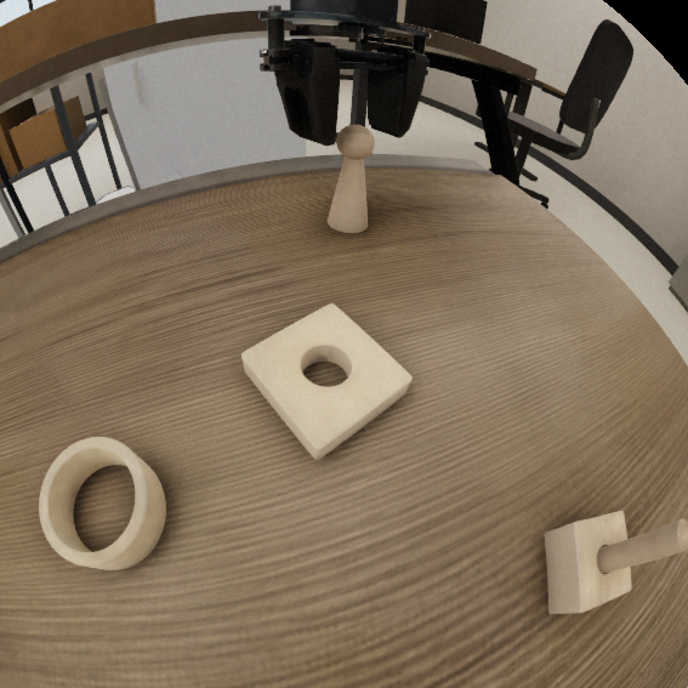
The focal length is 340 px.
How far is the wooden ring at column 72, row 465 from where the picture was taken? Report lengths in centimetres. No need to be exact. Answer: approx. 8 cm
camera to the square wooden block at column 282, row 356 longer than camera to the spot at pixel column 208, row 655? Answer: yes
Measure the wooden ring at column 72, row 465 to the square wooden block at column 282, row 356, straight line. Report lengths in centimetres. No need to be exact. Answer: approx. 8 cm
